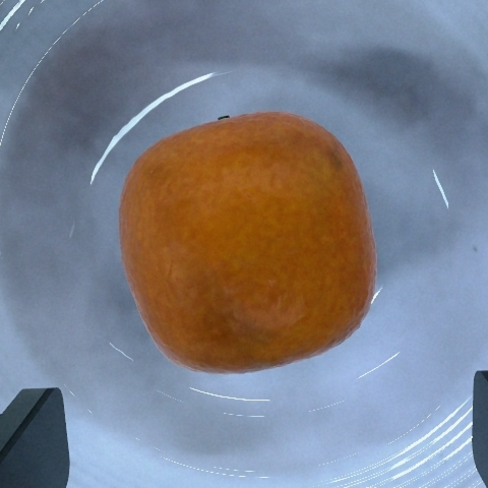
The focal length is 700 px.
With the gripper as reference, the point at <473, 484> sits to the right.
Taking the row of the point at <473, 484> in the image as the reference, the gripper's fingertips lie above it.
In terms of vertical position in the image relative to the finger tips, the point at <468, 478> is further down.
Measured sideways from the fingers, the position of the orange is 0.5 cm to the left.
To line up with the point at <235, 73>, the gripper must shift left.
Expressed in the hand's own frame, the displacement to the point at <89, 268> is 6.1 cm to the left, 0.8 cm up and 9.1 cm forward.
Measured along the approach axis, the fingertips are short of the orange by 2.3 cm.
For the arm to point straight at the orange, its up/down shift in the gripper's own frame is 2.7 cm up.
